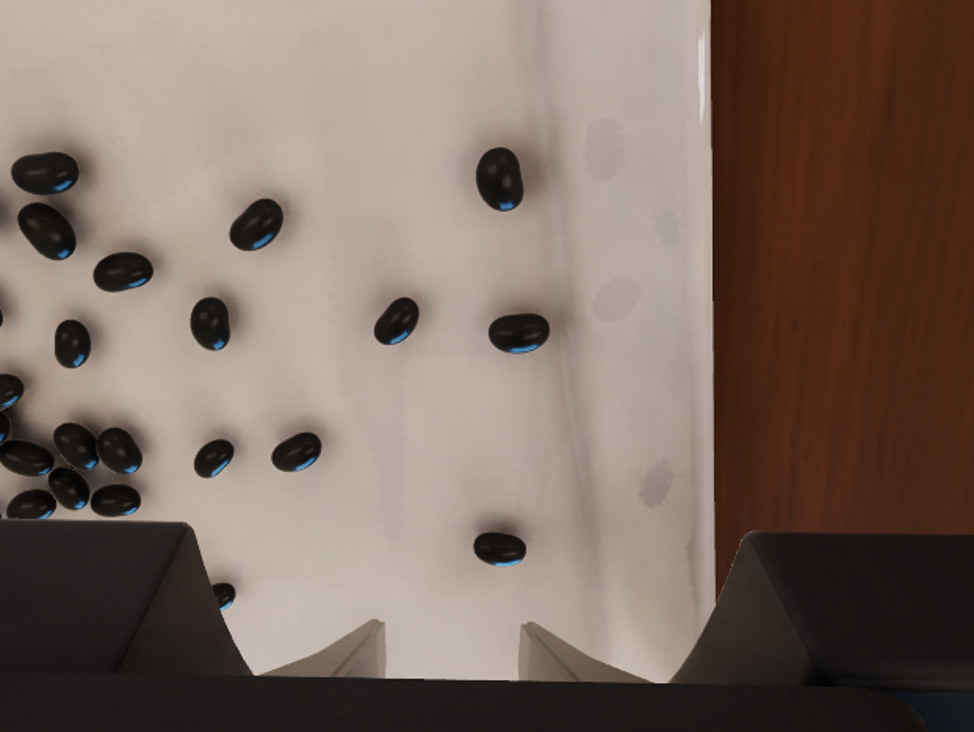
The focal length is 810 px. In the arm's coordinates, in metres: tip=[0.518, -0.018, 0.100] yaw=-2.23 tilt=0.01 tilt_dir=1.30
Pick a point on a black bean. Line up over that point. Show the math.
Black bean: pixel (495, 552)
Where the gripper would land: (453, 577)
Offset right in the image ~ 0.008 m
Offset up in the image ~ 0.014 m
Image right, in the arm's axes = (cos(yaw), sin(yaw)) = (cos(-2.23), sin(-2.23)) = (-0.612, -0.790)
Image up, in the arm's axes = (-sin(yaw), cos(yaw)) = (0.790, -0.612)
Move = offset right * image right + offset up * image up = 0.008 * (-0.612, -0.790) + 0.014 * (0.790, -0.612) = (0.006, -0.015) m
New position = tip + move = (0.518, -0.018) + (0.006, -0.015) = (0.524, -0.033) m
Distance to move = sqrt(0.006**2 + (-0.015)**2) = 0.016 m
Lined up before moving (within 0.02 m)? 0.016 < 0.02, so yes
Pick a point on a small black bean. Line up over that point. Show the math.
Small black bean: pixel (400, 314)
Where the gripper would land: (453, 577)
Offset right in the image ~ -0.010 m
Offset up in the image ~ 0.065 m
Image right, in the arm's axes = (cos(yaw), sin(yaw)) = (cos(-2.23), sin(-2.23)) = (-0.612, -0.790)
Image up, in the arm's axes = (-sin(yaw), cos(yaw)) = (0.790, -0.612)
Move = offset right * image right + offset up * image up = -0.010 * (-0.612, -0.790) + 0.065 * (0.790, -0.612) = (0.057, -0.032) m
New position = tip + move = (0.518, -0.018) + (0.057, -0.032) = (0.575, -0.050) m
Distance to move = sqrt(0.057**2 + (-0.032)**2) = 0.065 m
Lined up before moving (within 0.02 m)? 0.065 >= 0.02, so no
